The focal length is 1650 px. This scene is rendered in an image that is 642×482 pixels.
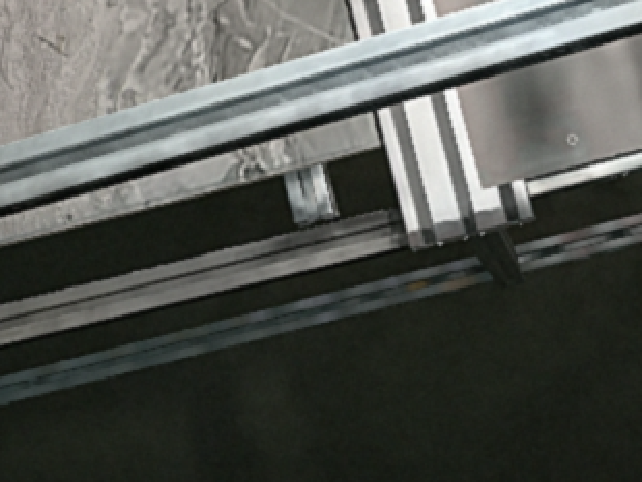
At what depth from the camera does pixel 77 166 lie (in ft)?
2.613

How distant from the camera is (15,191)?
2.625 ft

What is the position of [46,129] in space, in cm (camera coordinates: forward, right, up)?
(121.9, -20.4, 8.3)

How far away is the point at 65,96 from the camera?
1219 millimetres

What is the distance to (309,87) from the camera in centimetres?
79.2

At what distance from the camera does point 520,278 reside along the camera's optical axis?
5.985ft

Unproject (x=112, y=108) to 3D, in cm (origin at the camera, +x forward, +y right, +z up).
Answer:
(121.3, -15.4, 9.8)

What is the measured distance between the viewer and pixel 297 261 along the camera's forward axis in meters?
1.226

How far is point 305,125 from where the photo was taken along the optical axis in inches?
31.53

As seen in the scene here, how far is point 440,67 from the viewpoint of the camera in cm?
77.4

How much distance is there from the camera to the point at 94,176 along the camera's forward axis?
0.795 metres
